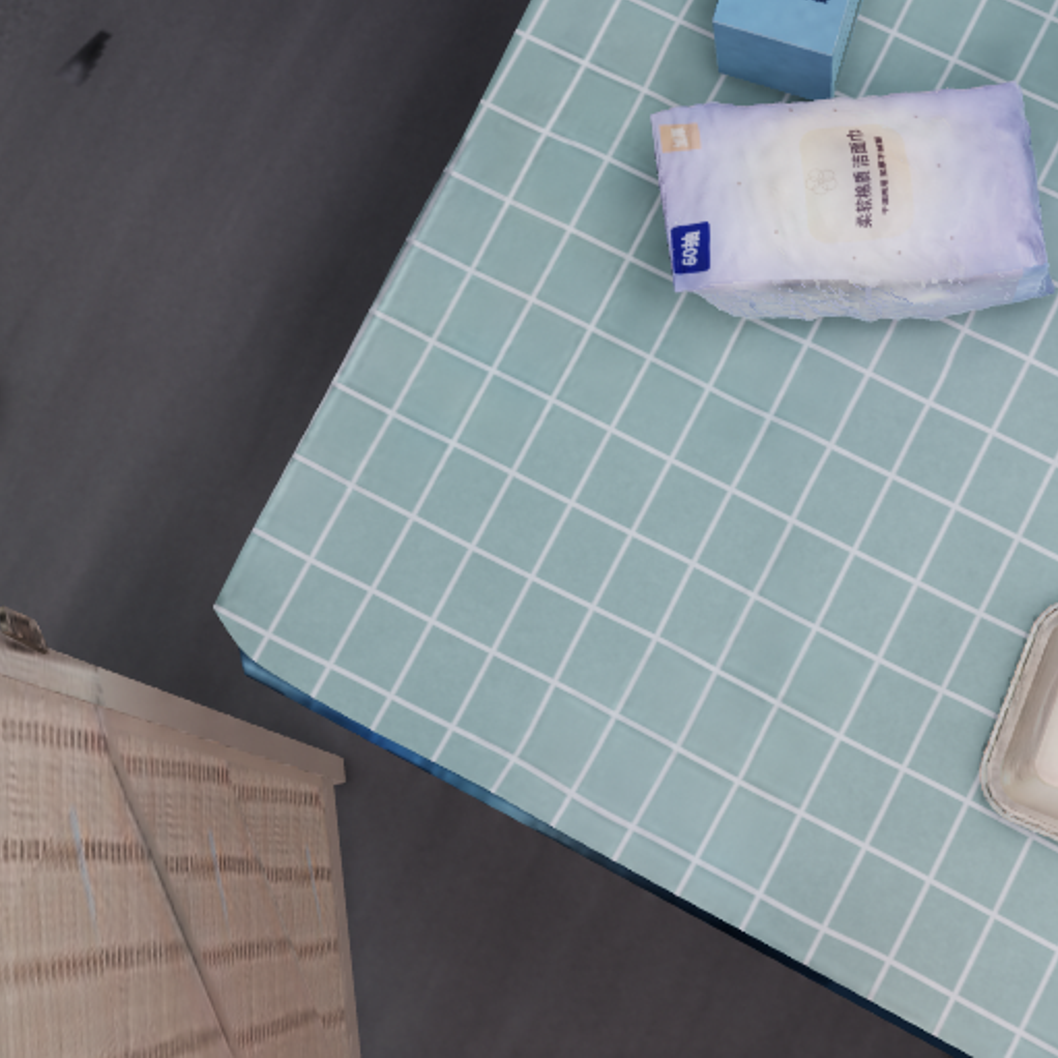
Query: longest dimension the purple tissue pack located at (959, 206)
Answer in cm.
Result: 20.1
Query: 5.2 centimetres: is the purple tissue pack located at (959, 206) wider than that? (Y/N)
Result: Y
